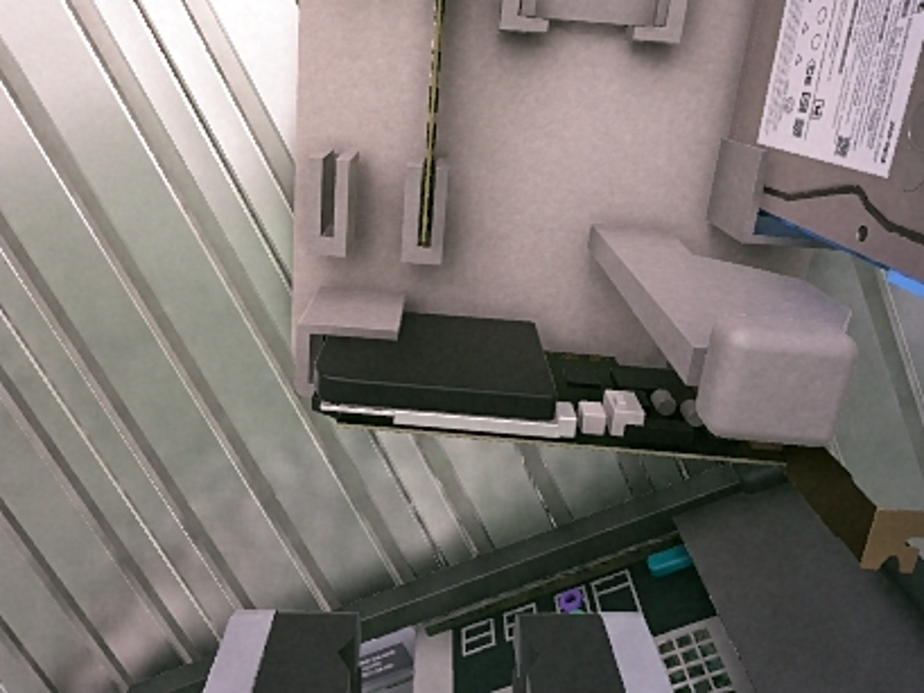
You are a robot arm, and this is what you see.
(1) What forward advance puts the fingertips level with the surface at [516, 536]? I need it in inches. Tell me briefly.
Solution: Close to 8.4 inches.
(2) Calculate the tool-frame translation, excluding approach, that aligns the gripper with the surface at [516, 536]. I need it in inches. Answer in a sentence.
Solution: Move the gripper 1.6 inches right and 5.6 inches down.
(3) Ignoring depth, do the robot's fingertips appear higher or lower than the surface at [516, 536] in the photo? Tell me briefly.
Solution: The robot's fingertips are lower in the photo.
